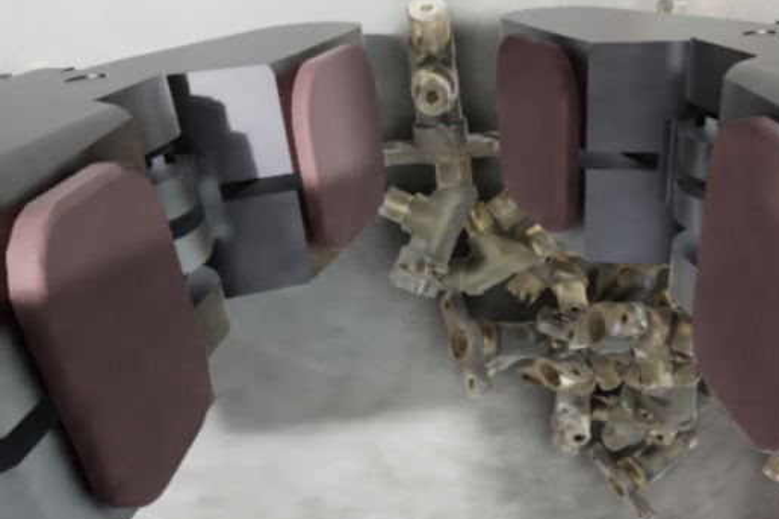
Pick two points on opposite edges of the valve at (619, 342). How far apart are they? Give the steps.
Physical size ≈ 3.3 cm
Edge pixels: (565, 338), (671, 347)
Size in the image = sqrt((671 - 565)^2 + (347 - 338)^2) = 106 px
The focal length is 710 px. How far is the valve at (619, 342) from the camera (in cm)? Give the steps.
Distance = focal length * physical size / size in the image = 710 * 3.3 / 106 = 22.1 cm
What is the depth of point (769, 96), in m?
0.065
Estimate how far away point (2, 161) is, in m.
0.055
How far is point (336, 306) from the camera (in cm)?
23.4
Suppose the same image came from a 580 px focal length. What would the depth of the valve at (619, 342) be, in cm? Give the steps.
Distance = focal length * physical size / size in the image = 580 * 3.3 / 106 = 18.1 cm
